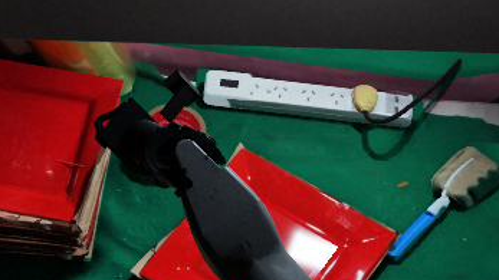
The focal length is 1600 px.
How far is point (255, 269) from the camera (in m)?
1.897
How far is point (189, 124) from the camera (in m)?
2.269
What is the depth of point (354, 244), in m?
2.176
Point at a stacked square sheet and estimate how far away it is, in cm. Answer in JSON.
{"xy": [69, 239], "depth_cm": 210.0}
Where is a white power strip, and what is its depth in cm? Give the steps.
Location: (308, 104)
Opposite edges: (204, 86), (353, 103)
Size in pixels = sqrt((353 - 204)^2 + (103 - 86)^2) = 150 px
Physical size ≈ 21.6 cm
Depth = focal length * physical size / size in pixels = 1600 * 21.6 / 150 = 230.4 cm
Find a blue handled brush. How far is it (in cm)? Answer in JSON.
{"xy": [472, 170], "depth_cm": 223.7}
